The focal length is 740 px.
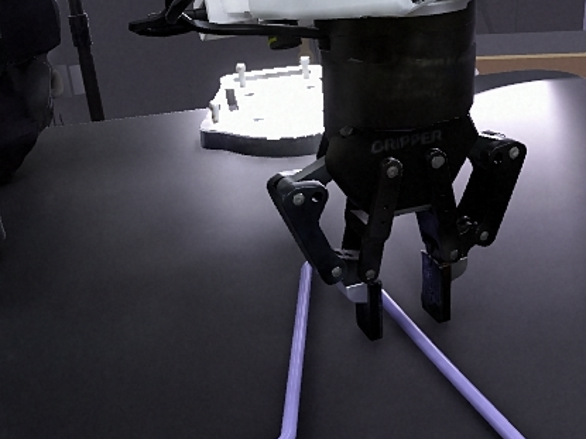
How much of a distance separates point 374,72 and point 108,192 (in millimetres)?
389

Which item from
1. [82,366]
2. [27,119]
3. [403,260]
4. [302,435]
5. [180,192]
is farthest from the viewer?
[27,119]

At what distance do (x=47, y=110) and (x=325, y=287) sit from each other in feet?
1.254

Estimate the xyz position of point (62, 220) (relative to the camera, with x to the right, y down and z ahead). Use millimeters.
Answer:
(-190, 1, 614)

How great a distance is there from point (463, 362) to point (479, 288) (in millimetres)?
79

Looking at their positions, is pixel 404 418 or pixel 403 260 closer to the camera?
pixel 404 418

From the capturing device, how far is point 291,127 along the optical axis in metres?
0.719

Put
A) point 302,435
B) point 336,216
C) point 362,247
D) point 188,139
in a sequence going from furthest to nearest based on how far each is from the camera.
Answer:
point 188,139
point 336,216
point 362,247
point 302,435

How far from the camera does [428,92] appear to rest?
1.096 feet

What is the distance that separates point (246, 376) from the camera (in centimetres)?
39.4

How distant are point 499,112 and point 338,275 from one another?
45.9cm

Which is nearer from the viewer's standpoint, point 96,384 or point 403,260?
point 96,384

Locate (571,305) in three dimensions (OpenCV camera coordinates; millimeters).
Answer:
(162, 50, 427)

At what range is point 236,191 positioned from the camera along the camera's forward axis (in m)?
0.639

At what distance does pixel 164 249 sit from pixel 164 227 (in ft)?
0.127

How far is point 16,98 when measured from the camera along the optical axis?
0.679 meters

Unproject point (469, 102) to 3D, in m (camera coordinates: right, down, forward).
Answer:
(0.084, -0.055, 0.353)

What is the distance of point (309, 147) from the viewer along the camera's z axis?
2.296 feet

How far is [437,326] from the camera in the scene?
0.420 meters

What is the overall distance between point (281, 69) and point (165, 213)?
1.291 ft

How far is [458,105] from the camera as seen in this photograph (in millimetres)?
346

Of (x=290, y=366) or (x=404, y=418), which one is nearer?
(x=404, y=418)

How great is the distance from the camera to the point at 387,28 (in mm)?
323
